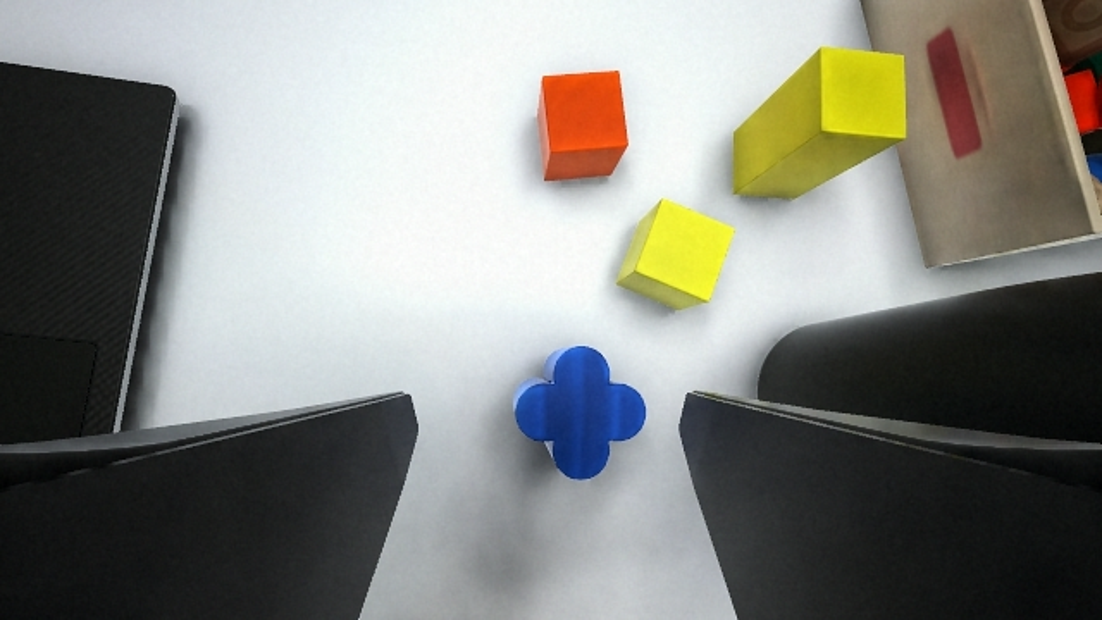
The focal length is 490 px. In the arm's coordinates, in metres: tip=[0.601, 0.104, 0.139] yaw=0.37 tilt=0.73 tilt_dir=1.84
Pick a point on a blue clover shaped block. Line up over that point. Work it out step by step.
Blue clover shaped block: at (584, 396)
Spot straight below the gripper: (534, 389)
Offset right in the picture ≈ 0.016 m
Offset up in the picture ≈ -0.002 m
Picture right, in the arm's axes = (cos(yaw), sin(yaw)) = (cos(0.37), sin(0.37)) = (0.932, 0.362)
Picture up, in the arm's axes = (-sin(yaw), cos(yaw)) = (-0.362, 0.932)
Move = offset right · picture right + offset up · picture up = 0.016 · (0.932, 0.362) + (-0.002) · (-0.362, 0.932) = (0.016, 0.004) m
New position = tip + move = (0.601, 0.104) + (0.016, 0.004) = (0.617, 0.108) m
Distance to move = √(0.016² + 0.004²) = 0.016 m
Lined up before the move (within 0.02 m)? 0.016 < 0.02, so yes
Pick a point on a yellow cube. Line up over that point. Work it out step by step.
Yellow cube: at (674, 240)
Spot straight below the gripper: (534, 389)
Offset right in the picture ≈ 0.052 m
Offset up in the picture ≈ 0.053 m
Picture right, in the arm's axes = (cos(yaw), sin(yaw)) = (cos(0.37), sin(0.37)) = (0.932, 0.362)
Picture up, in the arm's axes = (-sin(yaw), cos(yaw)) = (-0.362, 0.932)
Move = offset right · picture right + offset up · picture up = 0.052 · (0.932, 0.362) + 0.053 · (-0.362, 0.932) = (0.029, 0.068) m
New position = tip + move = (0.601, 0.104) + (0.029, 0.068) = (0.630, 0.172) m
Distance to move = √(0.029² + 0.068²) = 0.074 m
Lined up before the move (within 0.02 m)? 0.074 ≥ 0.02, so no
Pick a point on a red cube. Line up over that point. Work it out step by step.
Red cube: at (572, 148)
Spot straight below the gripper: (534, 389)
Offset right in the picture ≈ 0.014 m
Offset up in the picture ≈ 0.086 m
Picture right, in the arm's axes = (cos(yaw), sin(yaw)) = (cos(0.37), sin(0.37)) = (0.932, 0.362)
Picture up, in the arm's axes = (-sin(yaw), cos(yaw)) = (-0.362, 0.932)
Move = offset right · picture right + offset up · picture up = 0.014 · (0.932, 0.362) + 0.086 · (-0.362, 0.932) = (-0.018, 0.085) m
New position = tip + move = (0.601, 0.104) + (-0.018, 0.085) = (0.583, 0.189) m
Distance to move = √((-0.018)² + 0.085²) = 0.087 m
Lined up before the move (within 0.02 m)? 0.087 ≥ 0.02, so no
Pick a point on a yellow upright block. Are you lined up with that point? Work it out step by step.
Yellow upright block: at (822, 104)
Spot straight below the gripper: (534, 389)
Offset right in the picture ≈ 0.089 m
Offset up in the picture ≈ 0.090 m
Picture right, in the arm's axes = (cos(yaw), sin(yaw)) = (cos(0.37), sin(0.37)) = (0.932, 0.362)
Picture up, in the arm's axes = (-sin(yaw), cos(yaw)) = (-0.362, 0.932)
Move = offset right · picture right + offset up · picture up = 0.089 · (0.932, 0.362) + 0.090 · (-0.362, 0.932) = (0.050, 0.116) m
New position = tip + move = (0.601, 0.104) + (0.050, 0.116) = (0.651, 0.220) m
Distance to move = √(0.050² + 0.116²) = 0.126 m
Lined up (within 0.02 m)? 0.126 ≥ 0.02, so no
